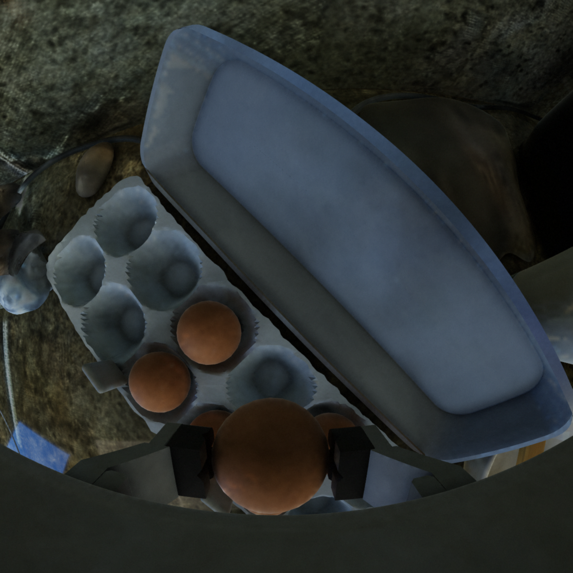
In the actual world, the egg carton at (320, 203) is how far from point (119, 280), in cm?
They're about 13.1cm apart.
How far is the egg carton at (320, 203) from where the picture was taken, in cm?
14.4cm.
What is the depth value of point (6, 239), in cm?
Somewhere near 11.1cm.
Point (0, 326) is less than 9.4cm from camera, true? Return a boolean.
False
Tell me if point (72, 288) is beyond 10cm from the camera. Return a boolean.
True
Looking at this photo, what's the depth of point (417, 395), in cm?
Maybe 16.2cm.
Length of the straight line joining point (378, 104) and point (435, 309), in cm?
It comes to 18.8cm.
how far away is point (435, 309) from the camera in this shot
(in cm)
The camera is 13.4cm from point (435, 309).
